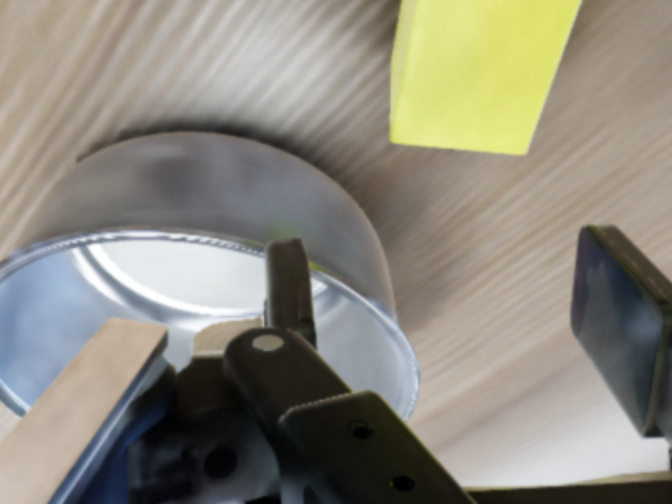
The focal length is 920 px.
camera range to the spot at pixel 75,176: 8.8 inches.
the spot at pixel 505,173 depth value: 9.6 inches.
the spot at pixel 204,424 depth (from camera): 4.7 inches.
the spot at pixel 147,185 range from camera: 8.2 inches.
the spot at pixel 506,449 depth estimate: 14.2 inches.
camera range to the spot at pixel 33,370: 10.3 inches.
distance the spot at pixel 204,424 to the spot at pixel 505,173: 5.7 inches.
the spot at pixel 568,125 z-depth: 9.0 inches.
